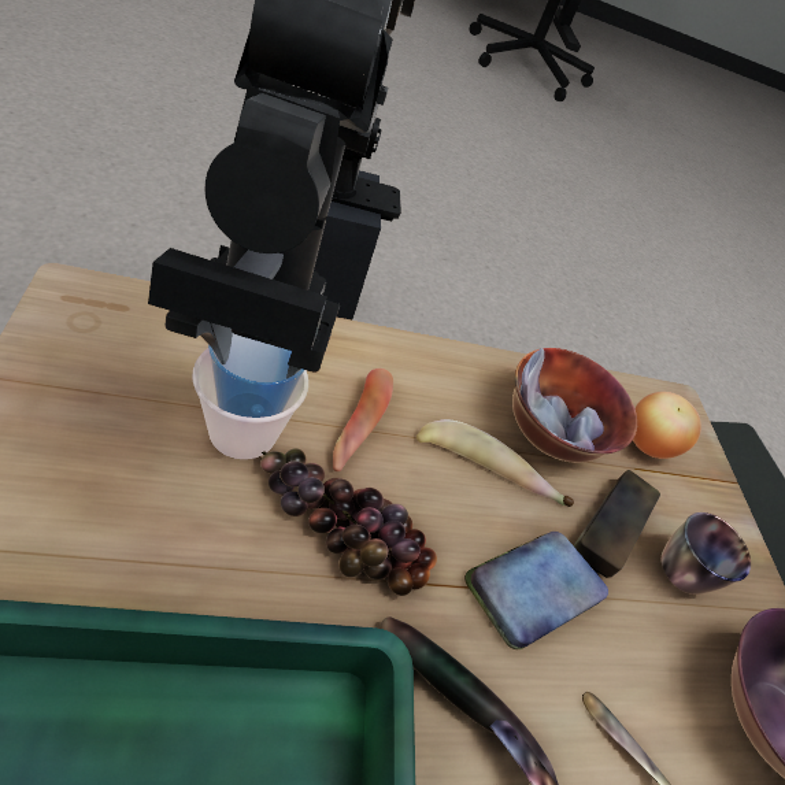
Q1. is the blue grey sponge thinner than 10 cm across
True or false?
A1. true

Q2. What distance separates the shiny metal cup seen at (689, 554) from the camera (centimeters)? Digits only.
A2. 58.4

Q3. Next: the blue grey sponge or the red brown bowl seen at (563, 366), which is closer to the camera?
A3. blue grey sponge

